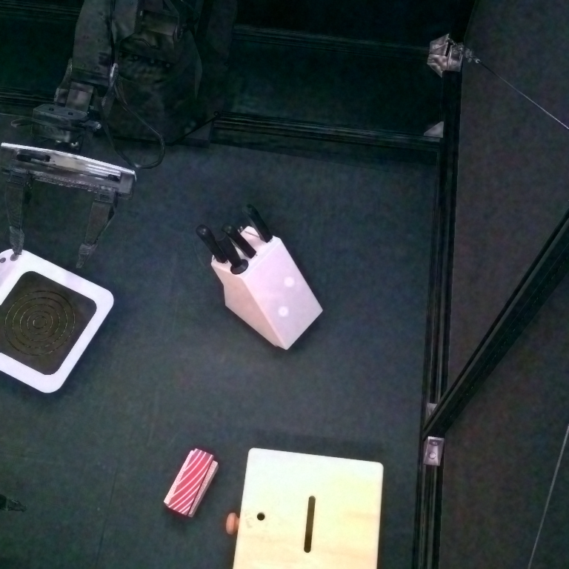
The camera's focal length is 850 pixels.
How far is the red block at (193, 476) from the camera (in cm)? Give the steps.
Real span ≈ 7.7 cm
Edge pixels: (177, 512), (205, 451)
Span in the image = √((205 - 177)² + (512 - 451)²) = 67 px
Depth = focal length × real span / span in the image = 850 × 7.7 / 67 = 97.7 cm
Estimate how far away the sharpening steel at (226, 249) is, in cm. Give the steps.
Real span ≈ 5.6 cm
Edge pixels: (215, 235), (243, 271)
Span in the image = √((243 - 215)² + (271 - 235)²) = 46 px
Depth = focal length × real span / span in the image = 850 × 5.6 / 46 = 103.5 cm
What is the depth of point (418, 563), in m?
0.989
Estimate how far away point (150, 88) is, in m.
1.158
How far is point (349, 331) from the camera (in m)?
1.127
